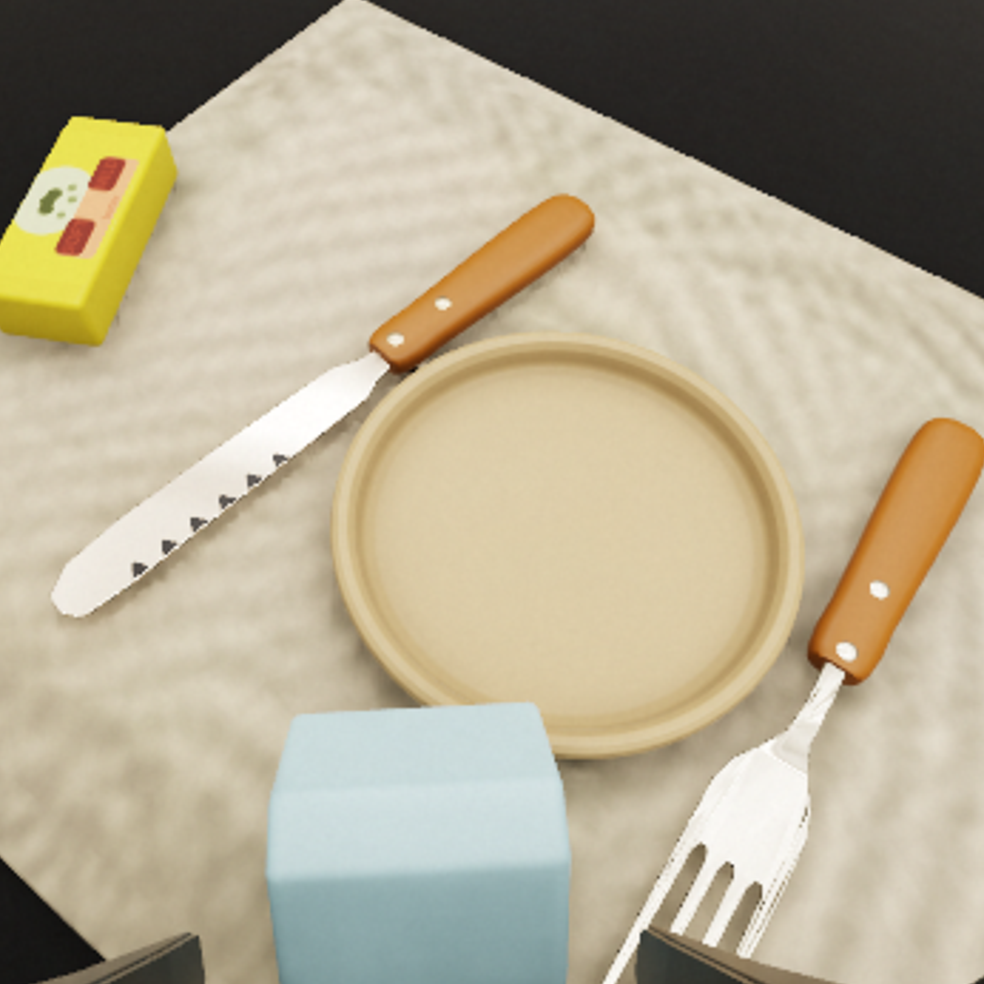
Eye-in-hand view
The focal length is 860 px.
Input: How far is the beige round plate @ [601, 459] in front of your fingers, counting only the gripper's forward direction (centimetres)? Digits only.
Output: 12.4
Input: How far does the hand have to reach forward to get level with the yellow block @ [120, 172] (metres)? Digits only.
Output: 0.193
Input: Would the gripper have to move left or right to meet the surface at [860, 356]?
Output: right
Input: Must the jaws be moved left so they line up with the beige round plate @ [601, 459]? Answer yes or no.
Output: no
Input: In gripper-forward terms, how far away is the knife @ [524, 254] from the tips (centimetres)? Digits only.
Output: 17.9
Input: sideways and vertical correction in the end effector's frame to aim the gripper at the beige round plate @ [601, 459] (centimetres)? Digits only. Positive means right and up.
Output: 5.1, 4.4
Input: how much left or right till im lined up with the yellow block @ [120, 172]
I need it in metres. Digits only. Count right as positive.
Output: -0.096
